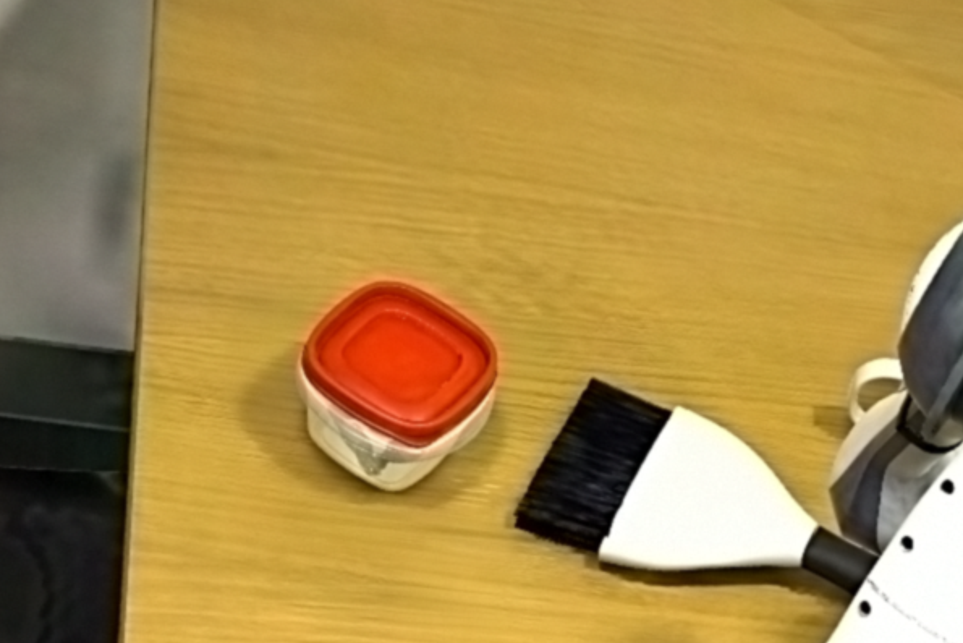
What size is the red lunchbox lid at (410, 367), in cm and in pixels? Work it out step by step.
Physical size ≈ 11.5 cm
Edge pixels: (327, 312), (474, 410)
Size in the image = √((474 - 327)² + (410 - 312)²) = 177 px
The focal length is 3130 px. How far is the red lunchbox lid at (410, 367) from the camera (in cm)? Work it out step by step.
Depth = focal length × physical size / size in the image = 3130 × 11.5 / 177 = 203.4 cm
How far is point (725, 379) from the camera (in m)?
2.20
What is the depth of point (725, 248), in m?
2.27
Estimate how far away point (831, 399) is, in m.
2.22
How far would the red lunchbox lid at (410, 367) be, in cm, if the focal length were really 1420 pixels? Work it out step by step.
Depth = focal length × physical size / size in the image = 1420 × 11.5 / 177 = 92.3 cm
